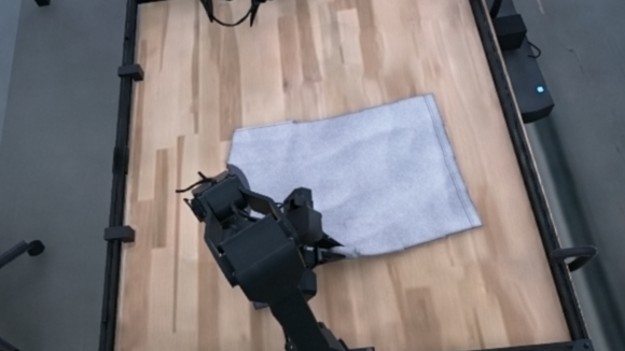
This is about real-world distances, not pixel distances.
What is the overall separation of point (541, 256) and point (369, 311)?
30.2cm

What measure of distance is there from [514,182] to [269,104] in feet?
1.602

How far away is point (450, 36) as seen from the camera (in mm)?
1118

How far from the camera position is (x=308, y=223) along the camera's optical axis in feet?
2.477

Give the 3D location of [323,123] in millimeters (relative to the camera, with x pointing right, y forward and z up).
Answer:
(22, 1037, 102)

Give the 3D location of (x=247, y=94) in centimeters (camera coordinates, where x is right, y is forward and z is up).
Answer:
(-13.6, 109.1, 16.8)

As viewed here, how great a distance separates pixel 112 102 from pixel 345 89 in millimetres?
1299

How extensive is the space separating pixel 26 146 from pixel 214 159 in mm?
1326

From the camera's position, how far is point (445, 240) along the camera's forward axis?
2.999 ft

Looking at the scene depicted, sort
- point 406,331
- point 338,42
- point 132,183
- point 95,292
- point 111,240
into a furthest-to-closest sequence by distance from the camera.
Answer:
1. point 95,292
2. point 338,42
3. point 132,183
4. point 111,240
5. point 406,331

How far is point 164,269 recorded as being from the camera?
3.039 feet

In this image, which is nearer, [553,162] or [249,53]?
[249,53]

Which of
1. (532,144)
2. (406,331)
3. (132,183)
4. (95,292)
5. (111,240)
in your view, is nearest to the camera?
(406,331)

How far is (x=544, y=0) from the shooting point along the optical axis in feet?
6.932

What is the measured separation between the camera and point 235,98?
108.8cm

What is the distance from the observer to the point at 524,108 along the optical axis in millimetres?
1141

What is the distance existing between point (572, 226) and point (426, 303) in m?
1.031

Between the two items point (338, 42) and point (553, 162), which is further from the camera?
point (553, 162)

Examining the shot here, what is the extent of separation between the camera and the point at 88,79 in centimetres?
211.5

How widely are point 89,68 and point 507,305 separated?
1893mm

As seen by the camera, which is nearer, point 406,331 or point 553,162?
point 406,331

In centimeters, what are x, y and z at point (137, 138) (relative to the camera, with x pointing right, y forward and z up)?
(-35.7, 106.1, 7.6)

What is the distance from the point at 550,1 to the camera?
2108mm
